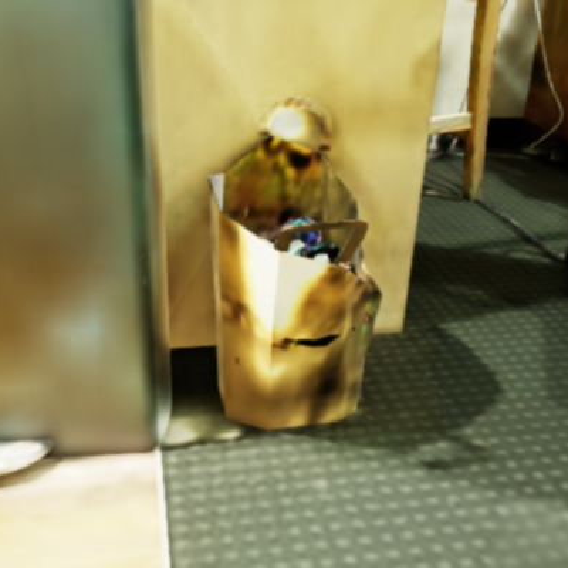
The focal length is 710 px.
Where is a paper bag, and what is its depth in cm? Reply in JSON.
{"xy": [318, 331], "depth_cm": 94.0}
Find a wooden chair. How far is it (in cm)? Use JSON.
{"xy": [483, 44], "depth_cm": 175.0}
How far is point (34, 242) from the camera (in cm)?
83.6
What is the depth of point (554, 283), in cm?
151.5
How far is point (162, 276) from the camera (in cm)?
95.2
